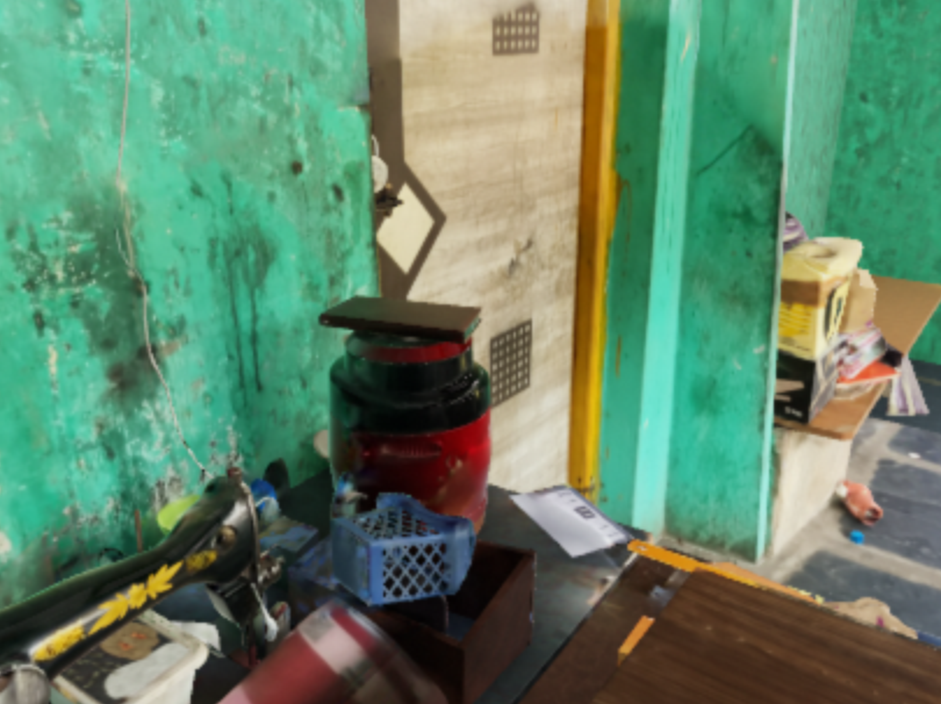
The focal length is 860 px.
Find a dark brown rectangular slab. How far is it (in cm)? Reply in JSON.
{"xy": [449, 328], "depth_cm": 95.4}
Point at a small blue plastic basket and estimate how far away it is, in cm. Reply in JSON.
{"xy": [361, 558], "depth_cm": 74.9}
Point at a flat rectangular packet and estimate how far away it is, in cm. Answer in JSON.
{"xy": [561, 507], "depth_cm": 112.5}
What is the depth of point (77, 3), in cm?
86.1
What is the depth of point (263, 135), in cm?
108.2
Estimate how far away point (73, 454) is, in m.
0.937
